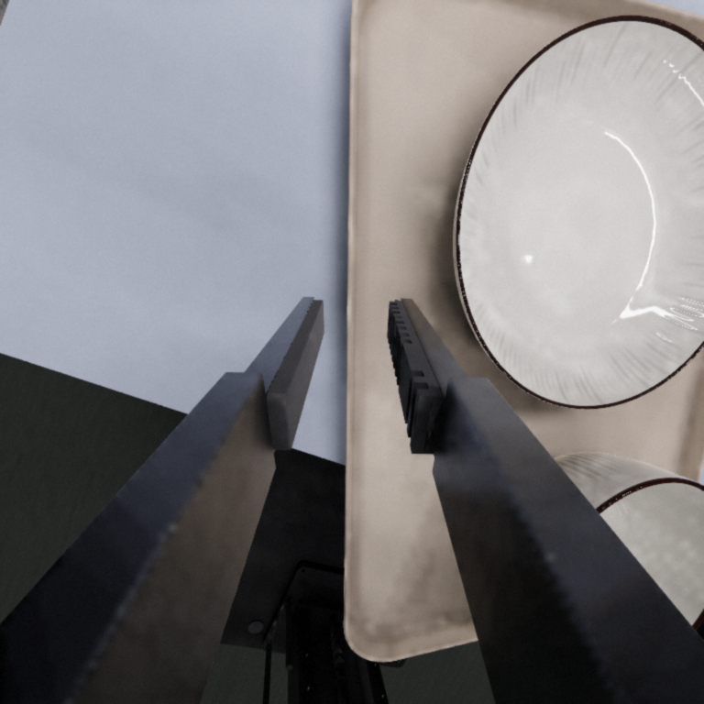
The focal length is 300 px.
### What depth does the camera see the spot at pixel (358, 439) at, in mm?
approx. 171 millimeters

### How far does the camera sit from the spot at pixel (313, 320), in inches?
approx. 3.0 inches

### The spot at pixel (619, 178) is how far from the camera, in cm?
approx. 16.7 centimeters

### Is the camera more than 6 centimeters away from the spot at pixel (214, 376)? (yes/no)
yes

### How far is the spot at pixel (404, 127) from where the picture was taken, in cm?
approx. 14.7 centimeters

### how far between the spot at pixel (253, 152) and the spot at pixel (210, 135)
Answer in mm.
approx. 19 millimeters

